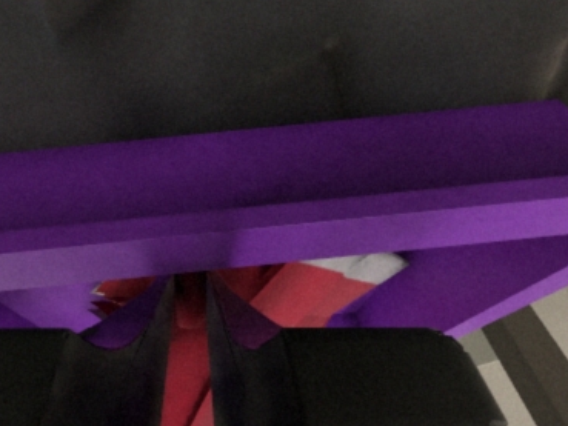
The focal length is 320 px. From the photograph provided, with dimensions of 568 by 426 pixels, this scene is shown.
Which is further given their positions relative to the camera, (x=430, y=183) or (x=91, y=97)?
(x=430, y=183)

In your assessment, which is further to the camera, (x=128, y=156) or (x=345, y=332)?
(x=128, y=156)

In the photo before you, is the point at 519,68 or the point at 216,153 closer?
the point at 216,153

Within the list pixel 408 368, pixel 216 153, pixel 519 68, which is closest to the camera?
pixel 408 368

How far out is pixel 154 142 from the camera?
12.4cm

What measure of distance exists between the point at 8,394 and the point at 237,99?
4.61 inches

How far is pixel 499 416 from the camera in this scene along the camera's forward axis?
0.034 m

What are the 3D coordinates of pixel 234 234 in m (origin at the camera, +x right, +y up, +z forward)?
(-0.015, -0.006, 0.088)

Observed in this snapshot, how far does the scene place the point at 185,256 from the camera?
91mm

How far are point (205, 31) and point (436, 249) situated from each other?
196mm

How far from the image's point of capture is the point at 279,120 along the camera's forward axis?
13.7 cm

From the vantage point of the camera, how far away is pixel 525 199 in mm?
108

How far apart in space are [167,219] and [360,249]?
63 millimetres

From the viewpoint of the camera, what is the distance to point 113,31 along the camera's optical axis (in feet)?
0.300

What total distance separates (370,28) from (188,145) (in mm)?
74

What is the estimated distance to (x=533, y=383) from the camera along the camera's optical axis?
53.8 cm

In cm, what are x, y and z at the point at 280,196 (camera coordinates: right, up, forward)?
(-0.3, 0.6, 11.5)

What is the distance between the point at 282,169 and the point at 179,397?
130 mm

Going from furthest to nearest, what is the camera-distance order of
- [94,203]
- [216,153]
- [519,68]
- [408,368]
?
[519,68], [216,153], [94,203], [408,368]

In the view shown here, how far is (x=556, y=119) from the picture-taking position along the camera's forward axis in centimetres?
15.9

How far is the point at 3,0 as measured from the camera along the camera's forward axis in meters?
0.076

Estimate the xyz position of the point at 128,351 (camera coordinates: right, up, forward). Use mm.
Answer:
(-30, -26, 54)
